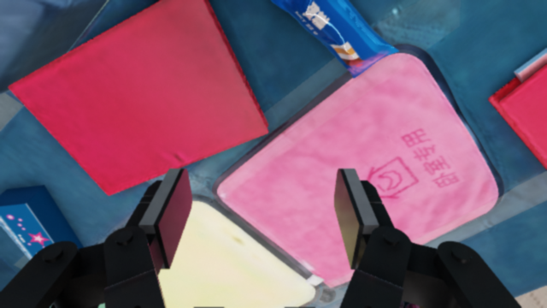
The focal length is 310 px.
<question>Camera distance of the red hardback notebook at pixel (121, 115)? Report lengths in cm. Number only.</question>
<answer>32.1</answer>
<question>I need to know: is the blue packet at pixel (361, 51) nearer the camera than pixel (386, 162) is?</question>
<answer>Yes.</answer>
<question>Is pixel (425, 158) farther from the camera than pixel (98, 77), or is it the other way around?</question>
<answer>pixel (425, 158)</answer>
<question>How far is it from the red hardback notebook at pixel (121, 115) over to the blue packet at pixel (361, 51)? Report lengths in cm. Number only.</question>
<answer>24.7</answer>
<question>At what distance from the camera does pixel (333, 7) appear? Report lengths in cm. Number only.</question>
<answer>24.4</answer>
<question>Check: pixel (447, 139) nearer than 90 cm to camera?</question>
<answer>Yes.</answer>
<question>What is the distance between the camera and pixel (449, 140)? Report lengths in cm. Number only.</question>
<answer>35.2</answer>
